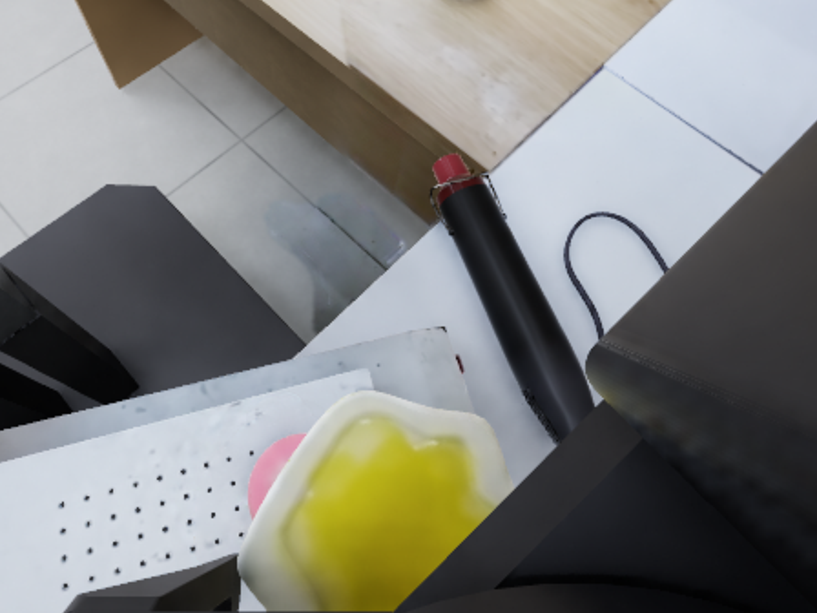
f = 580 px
required lateral move for the black heat gun at (x=482, y=258):
right
the black heat gun at (x=482, y=258) offset above or below gripper aim (wrist camera):
up by 0.097 metres
